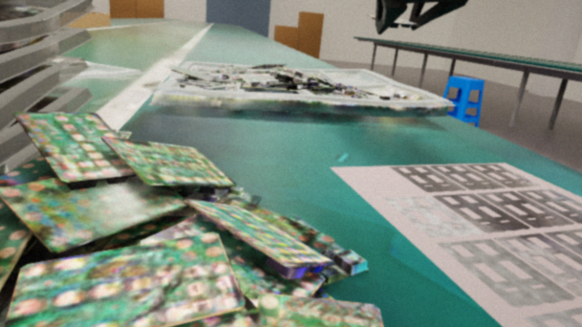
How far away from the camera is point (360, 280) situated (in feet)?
0.632

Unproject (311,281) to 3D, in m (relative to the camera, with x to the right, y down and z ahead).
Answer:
(0.008, 0.048, 0.166)

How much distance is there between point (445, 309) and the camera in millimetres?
178

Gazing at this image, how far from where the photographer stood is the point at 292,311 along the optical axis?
136mm

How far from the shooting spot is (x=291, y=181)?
12.08 inches

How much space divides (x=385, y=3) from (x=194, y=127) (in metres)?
0.224

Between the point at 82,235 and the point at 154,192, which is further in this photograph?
the point at 154,192

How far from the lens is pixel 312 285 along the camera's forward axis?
6.45 inches

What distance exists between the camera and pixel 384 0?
38.9cm

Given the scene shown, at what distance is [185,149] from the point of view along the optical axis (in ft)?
0.783

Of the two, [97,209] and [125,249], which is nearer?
[125,249]

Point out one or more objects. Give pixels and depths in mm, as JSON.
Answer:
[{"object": "green circuit board", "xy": [149, 159], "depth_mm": 200}]

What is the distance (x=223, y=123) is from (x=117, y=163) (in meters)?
0.263

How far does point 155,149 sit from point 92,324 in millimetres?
114

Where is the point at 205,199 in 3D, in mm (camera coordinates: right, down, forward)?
(-51, 22, 246)

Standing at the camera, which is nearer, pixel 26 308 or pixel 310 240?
pixel 26 308

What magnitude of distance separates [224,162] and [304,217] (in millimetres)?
109

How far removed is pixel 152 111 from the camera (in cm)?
47.6
